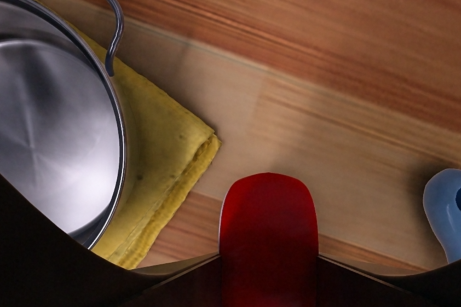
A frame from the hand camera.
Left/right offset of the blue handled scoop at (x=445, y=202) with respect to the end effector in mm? right by 70 millimeters
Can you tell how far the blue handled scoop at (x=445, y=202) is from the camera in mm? roughly 126 millimeters
